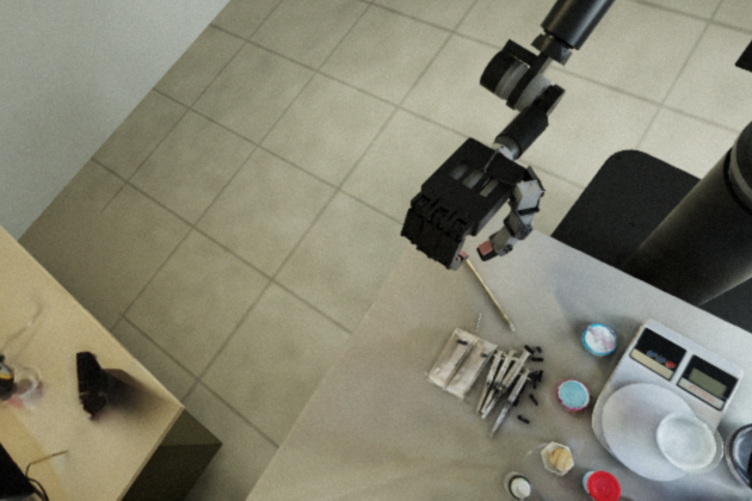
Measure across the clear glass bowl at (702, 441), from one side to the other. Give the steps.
Physical size ~ 8.1 cm
Opposite edges: (674, 465), (705, 418)
Apparent size = sqrt((705 - 674)**2 + (465 - 418)**2) = 56 px
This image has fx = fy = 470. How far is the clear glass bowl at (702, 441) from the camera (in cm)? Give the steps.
Depth = focal length * physical size / apparent size = 470 * 8.1 / 56 = 68.0 cm
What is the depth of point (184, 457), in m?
1.444
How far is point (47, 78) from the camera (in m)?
1.929
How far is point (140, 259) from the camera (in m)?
1.983
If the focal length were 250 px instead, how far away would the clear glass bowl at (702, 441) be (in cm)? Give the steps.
Depth = focal length * physical size / apparent size = 250 * 8.1 / 56 = 36.2 cm
